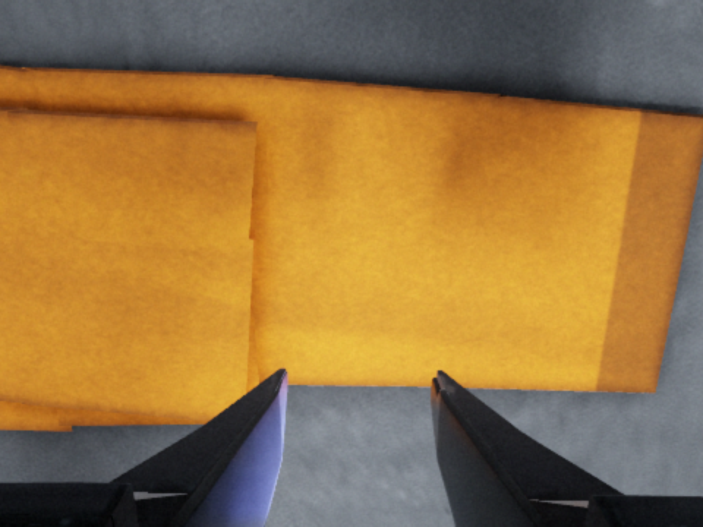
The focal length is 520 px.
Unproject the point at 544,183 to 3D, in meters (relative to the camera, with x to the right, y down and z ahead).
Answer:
(0.068, -0.028, 0.185)

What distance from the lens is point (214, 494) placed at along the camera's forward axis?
0.082 metres

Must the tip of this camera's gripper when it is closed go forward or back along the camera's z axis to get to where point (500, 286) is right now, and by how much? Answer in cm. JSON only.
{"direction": "forward", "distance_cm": 5.9}

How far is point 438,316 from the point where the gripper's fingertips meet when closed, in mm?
71

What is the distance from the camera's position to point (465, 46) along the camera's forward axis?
0.180 m

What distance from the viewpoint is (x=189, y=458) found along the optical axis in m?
0.088

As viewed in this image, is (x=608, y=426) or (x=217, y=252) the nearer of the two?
(x=217, y=252)

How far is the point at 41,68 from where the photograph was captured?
17.7 centimetres

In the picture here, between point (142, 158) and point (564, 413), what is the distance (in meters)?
0.192

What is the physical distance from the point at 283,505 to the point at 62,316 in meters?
0.123

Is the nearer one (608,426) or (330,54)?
(330,54)

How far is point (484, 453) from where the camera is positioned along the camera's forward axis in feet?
0.301

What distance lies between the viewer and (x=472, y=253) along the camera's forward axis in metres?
0.192

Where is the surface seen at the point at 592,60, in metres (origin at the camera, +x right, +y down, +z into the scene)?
(0.083, -0.070, 0.181)

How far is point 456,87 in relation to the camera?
183 mm

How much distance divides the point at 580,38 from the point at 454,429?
14.4cm

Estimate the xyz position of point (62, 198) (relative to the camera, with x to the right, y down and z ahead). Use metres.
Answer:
(-0.101, -0.023, 0.178)

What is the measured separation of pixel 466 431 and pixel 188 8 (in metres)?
0.162

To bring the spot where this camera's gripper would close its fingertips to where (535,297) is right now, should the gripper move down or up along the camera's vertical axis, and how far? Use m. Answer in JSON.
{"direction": "up", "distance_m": 0.020}

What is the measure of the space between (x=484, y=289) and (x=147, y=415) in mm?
139

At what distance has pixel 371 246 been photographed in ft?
0.628

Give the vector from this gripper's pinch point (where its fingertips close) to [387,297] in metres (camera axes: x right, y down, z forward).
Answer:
(0.011, -0.020, 0.060)

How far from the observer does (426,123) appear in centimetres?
18.0

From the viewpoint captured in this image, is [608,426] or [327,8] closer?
[327,8]

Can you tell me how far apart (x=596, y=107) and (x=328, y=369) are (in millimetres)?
136
